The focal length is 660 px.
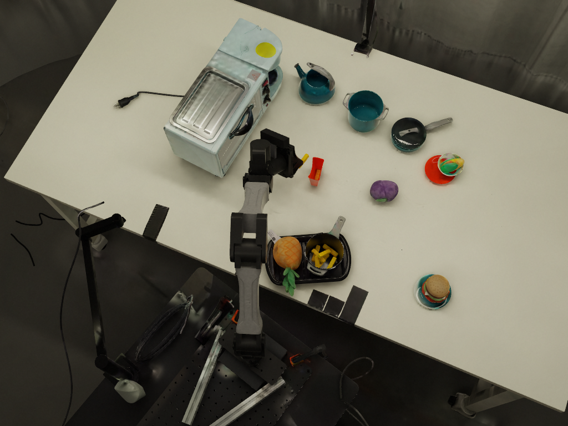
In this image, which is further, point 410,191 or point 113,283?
point 113,283

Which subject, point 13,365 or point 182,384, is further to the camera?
point 13,365

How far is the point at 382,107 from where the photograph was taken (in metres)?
2.11

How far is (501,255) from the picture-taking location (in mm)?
1992

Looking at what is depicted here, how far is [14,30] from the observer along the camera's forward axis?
2958 mm

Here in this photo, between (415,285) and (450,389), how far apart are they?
84.8 centimetres

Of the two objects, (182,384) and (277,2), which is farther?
(277,2)

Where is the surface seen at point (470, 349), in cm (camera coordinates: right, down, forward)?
(53.2, 39.0, 189.3)

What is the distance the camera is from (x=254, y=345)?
1737 millimetres

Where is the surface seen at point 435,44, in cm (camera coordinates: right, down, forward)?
(54.7, -60.9, 239.3)

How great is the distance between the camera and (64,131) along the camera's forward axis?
220.3 centimetres

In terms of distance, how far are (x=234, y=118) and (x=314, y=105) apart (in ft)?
1.17

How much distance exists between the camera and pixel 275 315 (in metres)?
2.74

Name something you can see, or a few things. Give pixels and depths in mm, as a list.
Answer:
- red box [318,161]: 2076 mm
- light blue toy oven [248,61]: 2030 mm
- orange plush pineapple [284,253]: 1927 mm
- teal kettle [315,94]: 2159 mm
- black saucepan [317,240]: 1982 mm
- metal tray [219,94]: 2002 mm

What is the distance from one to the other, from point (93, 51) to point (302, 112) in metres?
0.77

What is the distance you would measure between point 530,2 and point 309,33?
0.72 m

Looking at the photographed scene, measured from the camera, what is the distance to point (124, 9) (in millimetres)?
2380

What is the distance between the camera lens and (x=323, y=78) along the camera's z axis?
2.24m
